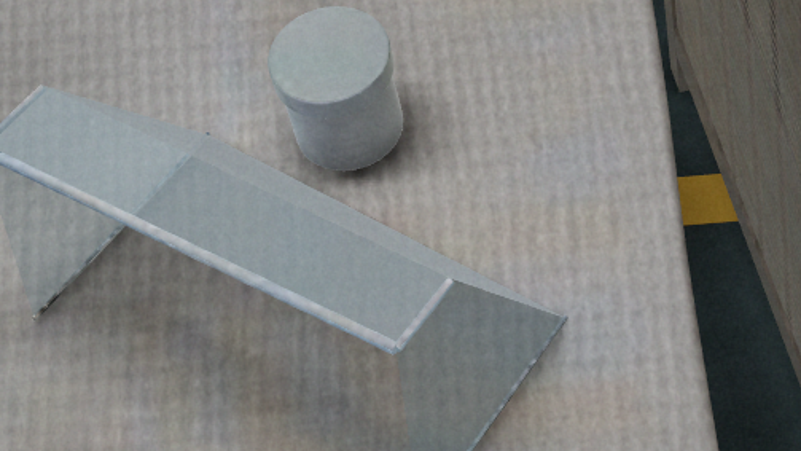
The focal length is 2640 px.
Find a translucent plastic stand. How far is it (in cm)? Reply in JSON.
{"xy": [292, 228], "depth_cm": 95.9}
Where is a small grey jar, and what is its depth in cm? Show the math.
Position in the image: (347, 153)
Edge pixels: (297, 144), (402, 114)
Apparent size = √((402 - 297)² + (144 - 114)²) = 109 px
Physical size ≈ 4.5 cm
Distance = focal length × physical size / apparent size = 2640 × 4.5 / 109 = 109.0 cm
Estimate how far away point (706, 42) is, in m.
1.871
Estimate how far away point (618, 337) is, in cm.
103.7
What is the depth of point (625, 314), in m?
1.043
